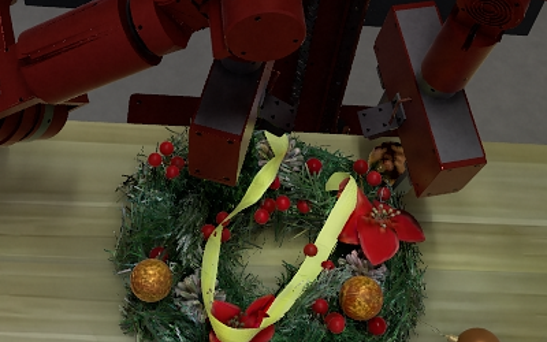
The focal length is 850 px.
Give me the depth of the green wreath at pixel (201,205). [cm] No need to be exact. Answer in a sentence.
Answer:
The camera sees the green wreath at pixel (201,205) at a depth of 81 cm.
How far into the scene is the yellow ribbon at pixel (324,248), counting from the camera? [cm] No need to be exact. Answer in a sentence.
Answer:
The yellow ribbon at pixel (324,248) appears at a camera distance of 81 cm.
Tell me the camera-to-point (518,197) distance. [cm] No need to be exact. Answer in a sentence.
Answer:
The z-distance from the camera to point (518,197) is 94 cm.
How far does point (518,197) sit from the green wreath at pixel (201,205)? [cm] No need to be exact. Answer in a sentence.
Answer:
As the crow flies, the green wreath at pixel (201,205) to point (518,197) is 36 cm.
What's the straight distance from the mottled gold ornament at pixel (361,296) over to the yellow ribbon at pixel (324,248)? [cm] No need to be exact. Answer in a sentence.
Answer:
Measured in 3D, the distance from the mottled gold ornament at pixel (361,296) to the yellow ribbon at pixel (324,248) is 7 cm.
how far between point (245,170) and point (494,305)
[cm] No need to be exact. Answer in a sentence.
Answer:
Measured point to point, point (245,170) and point (494,305) are 29 cm apart.
